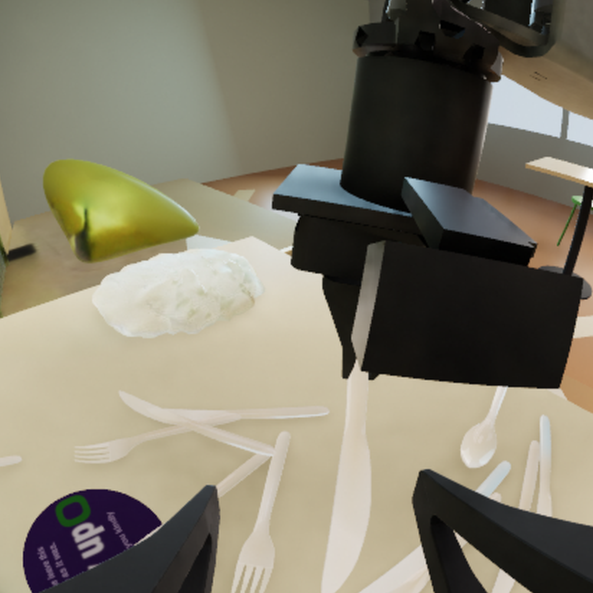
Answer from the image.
**Question:** What's the distance to the white plastic bag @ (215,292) from the camera position? Tell me briefly.
**Answer:** About 0.412 m.

**Question:** How far above or below the gripper's pointing line does the white knife @ (357,511) sit in the in-hand camera? Tell me briefly.
**Answer:** Approximately 0.035 m down.

**Question:** Is the white knife @ (357,511) to the gripper's left or to its right? Tell me briefly.
**Answer:** From what I can see, right.

**Question:** Right or left: which way to slide the gripper toward the white plastic bag? Tell me briefly.
**Answer:** Pretty sure it's left.

